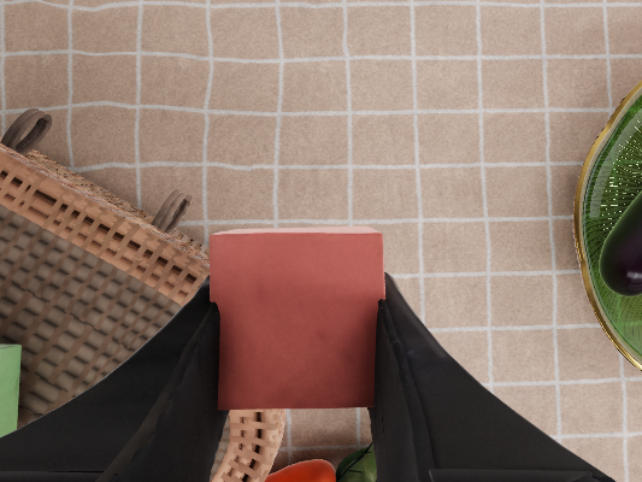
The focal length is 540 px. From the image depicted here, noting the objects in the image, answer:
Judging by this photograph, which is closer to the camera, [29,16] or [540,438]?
[540,438]

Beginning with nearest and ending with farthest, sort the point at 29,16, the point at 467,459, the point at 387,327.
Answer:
the point at 467,459, the point at 387,327, the point at 29,16

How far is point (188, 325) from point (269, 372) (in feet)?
0.063

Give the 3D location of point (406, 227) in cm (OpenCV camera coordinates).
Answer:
(6.0, -1.0, 37.9)

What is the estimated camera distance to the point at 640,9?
39.4 centimetres

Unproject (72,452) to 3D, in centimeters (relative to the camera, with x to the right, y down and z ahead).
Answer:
(-2.9, 2.5, 6.3)

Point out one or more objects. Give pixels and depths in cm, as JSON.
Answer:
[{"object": "red cube block", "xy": [298, 287], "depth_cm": 10.6}]

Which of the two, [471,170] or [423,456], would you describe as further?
[471,170]

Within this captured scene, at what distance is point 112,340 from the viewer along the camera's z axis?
218 mm

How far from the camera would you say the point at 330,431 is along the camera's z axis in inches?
14.63

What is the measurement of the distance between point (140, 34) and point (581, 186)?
31.5 centimetres

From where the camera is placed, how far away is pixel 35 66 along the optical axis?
37.5 cm

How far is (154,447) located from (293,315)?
4.2cm

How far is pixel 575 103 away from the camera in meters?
0.389

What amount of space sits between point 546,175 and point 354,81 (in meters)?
0.153

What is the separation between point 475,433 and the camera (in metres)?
0.068

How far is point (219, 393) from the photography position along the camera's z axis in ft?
0.355

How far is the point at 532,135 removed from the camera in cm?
38.6
